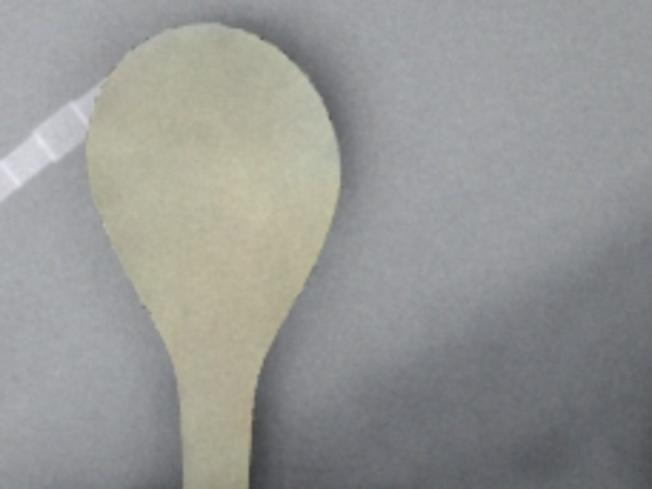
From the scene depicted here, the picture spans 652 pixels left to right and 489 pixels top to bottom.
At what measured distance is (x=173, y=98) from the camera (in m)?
0.083

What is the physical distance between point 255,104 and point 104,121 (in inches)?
0.80

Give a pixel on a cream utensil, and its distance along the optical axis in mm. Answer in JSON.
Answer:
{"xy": [201, 213], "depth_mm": 94}

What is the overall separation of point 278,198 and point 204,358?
26 millimetres

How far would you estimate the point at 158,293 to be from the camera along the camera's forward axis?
3.61 inches

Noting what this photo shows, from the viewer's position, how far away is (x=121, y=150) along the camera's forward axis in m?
0.085

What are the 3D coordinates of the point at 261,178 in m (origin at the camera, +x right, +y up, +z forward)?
(-0.009, 0.009, 0.092)

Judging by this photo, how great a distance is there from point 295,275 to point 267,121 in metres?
0.023

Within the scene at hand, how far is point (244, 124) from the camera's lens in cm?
8.7

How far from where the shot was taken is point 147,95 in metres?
0.081

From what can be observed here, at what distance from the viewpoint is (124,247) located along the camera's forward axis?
0.089 meters

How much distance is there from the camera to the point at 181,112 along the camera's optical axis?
0.085m

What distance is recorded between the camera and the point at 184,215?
93mm

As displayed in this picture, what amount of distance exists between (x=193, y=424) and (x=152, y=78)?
0.052 meters

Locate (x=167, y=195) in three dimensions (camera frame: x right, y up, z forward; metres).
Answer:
(-0.023, 0.007, 0.091)
